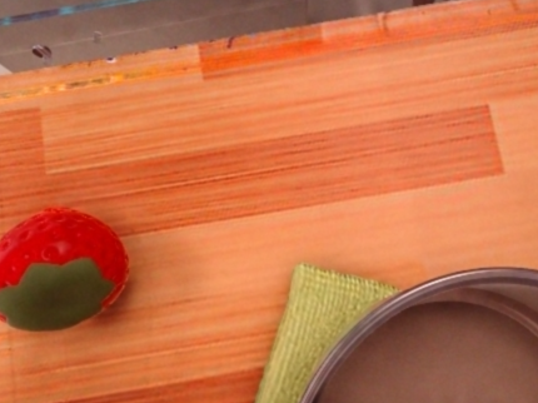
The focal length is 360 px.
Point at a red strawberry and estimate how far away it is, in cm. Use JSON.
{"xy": [53, 268], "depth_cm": 10.4}
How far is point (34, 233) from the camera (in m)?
0.106
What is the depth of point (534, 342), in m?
0.104
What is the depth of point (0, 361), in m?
0.137
